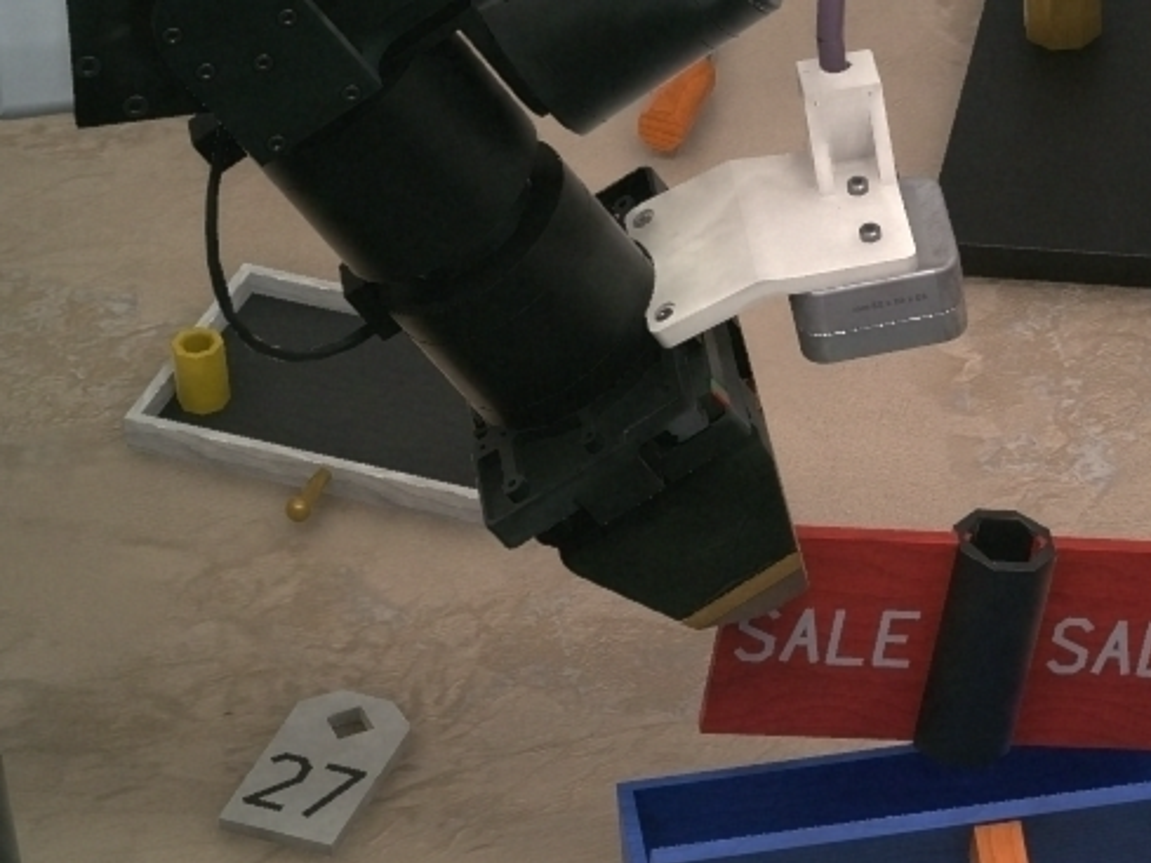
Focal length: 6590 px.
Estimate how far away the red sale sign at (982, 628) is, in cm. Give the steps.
Actual size ≈ 7.1 cm
Edges: (964, 768), (999, 510)
Size in the image = sqrt((999 - 964)^2 + (768 - 510)^2) = 260 px
Depth = focal length * actual size / size in the image = 6590 * 7.1 / 260 = 180.0 cm
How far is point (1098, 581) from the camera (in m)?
1.710
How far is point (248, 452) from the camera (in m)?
2.004
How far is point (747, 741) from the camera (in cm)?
190.7
